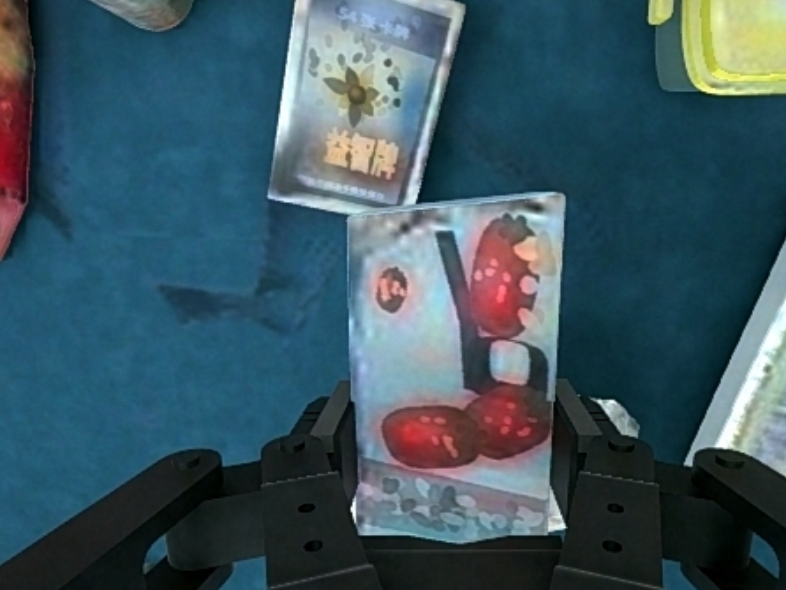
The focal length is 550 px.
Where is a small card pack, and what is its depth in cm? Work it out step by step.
Location: (358, 97)
Edges: (285, 75), (438, 113)
Span in the image = √((438 - 285)² + (113 - 75)²) = 158 px
Physical span ≈ 6.0 cm
Depth = focal length · physical span / span in the image = 550 · 6.0 / 158 = 20.9 cm
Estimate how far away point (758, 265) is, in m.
0.27
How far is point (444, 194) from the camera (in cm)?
26.0
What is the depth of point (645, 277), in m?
0.27
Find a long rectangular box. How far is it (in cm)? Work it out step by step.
Location: (441, 413)
Edges: (350, 367), (556, 367)
Span in the image = 556 - 350 = 206 px
Physical span ≈ 4.9 cm
Depth = focal length · physical span / span in the image = 550 · 4.9 / 206 = 13.1 cm
